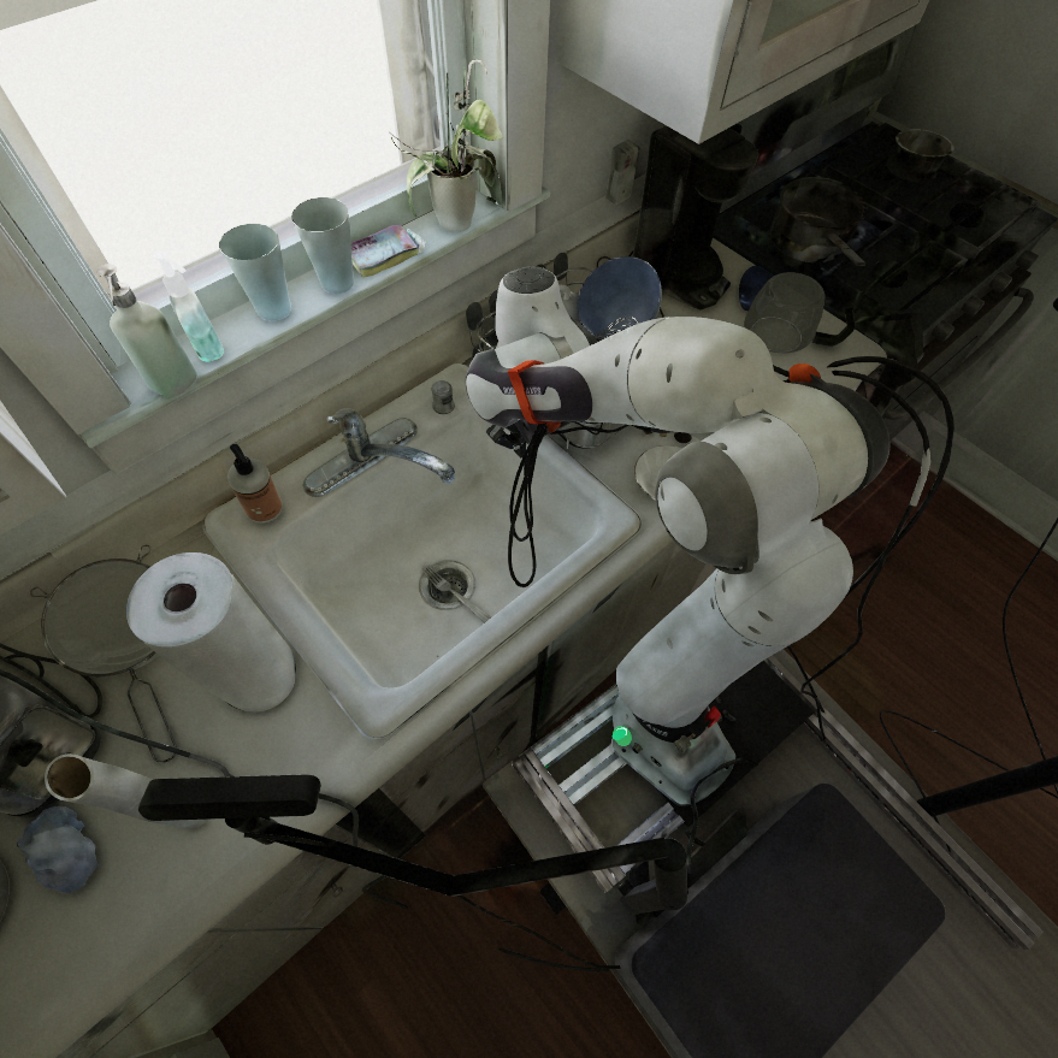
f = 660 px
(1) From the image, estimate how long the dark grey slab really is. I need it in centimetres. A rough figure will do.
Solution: 41 centimetres
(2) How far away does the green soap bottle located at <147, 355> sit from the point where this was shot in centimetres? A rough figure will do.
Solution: 94 centimetres
